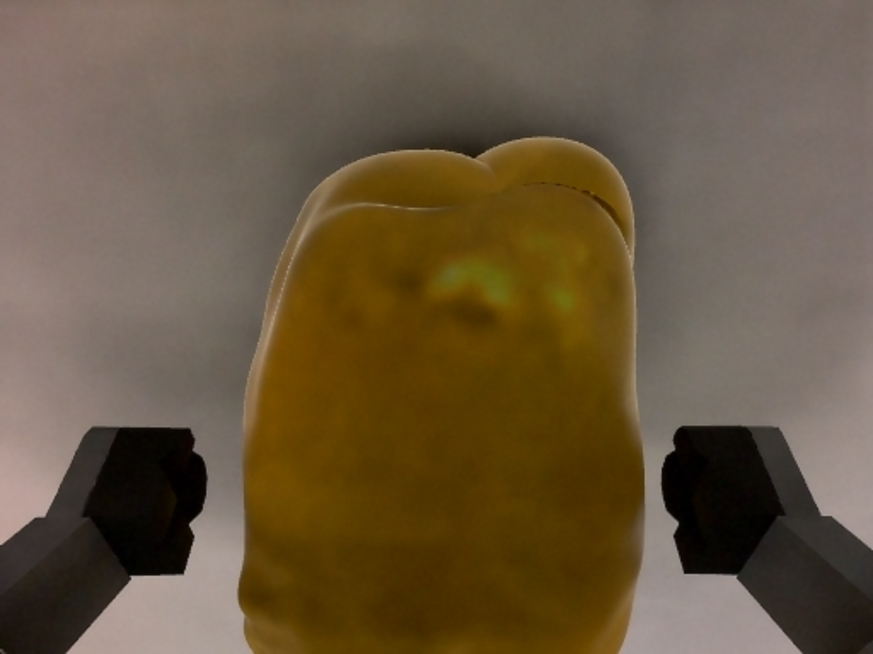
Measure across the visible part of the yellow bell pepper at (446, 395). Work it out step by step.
Actual size ≈ 5.2 cm
Edge pixels: (245, 395), (635, 395)
Size in the image = 635 - 245 = 390 px
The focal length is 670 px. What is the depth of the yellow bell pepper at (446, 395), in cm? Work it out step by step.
Distance from the camera = focal length · actual size / size in the image = 670 · 5.2 / 390 = 8.9 cm
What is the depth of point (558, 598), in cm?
9.8
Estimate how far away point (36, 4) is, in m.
0.101
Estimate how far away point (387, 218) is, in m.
0.085
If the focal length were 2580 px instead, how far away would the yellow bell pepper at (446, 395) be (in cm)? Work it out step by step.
Distance from the camera = focal length · actual size / size in the image = 2580 · 5.2 / 390 = 34.4 cm
